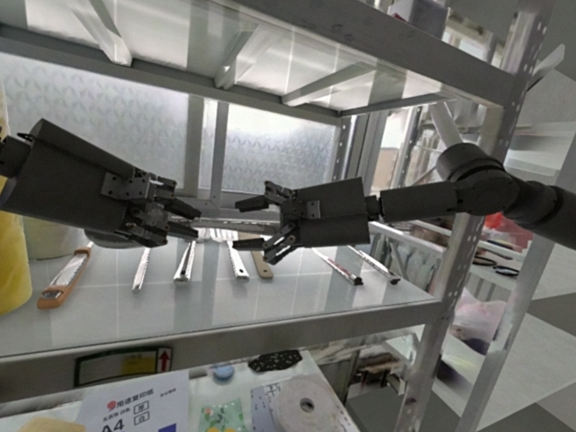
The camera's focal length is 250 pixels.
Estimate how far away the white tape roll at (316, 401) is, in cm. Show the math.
Actual size ≈ 16.8 cm
Opposite edges: (276, 404), (335, 419)
Size in pixels = √((335 − 276)² + (419 − 404)²) = 61 px
Depth = focal length × actual size ÷ size in pixels = 250 × 16.8 ÷ 61 = 68.9 cm
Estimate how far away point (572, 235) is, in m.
0.318
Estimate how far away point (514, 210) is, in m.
0.336
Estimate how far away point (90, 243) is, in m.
0.472
